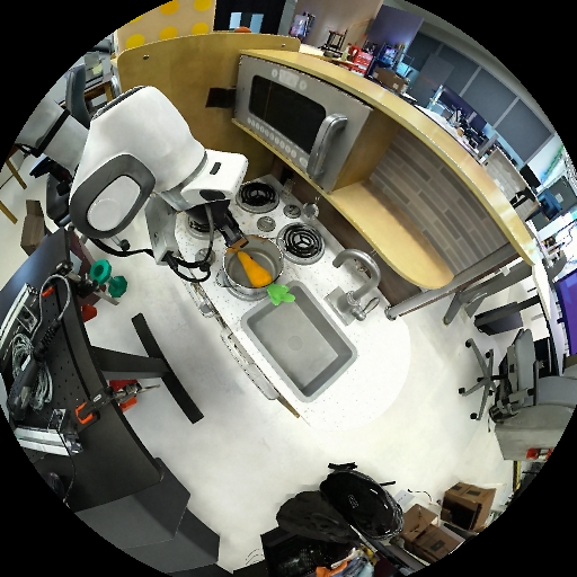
distance camera to the backpack at (x=374, y=499) - 532 mm.
d(the desk chair at (x=515, y=366), the orange carrot at (x=256, y=280)) - 1596 mm.
the desk chair at (x=515, y=366) camera depth - 724 mm.
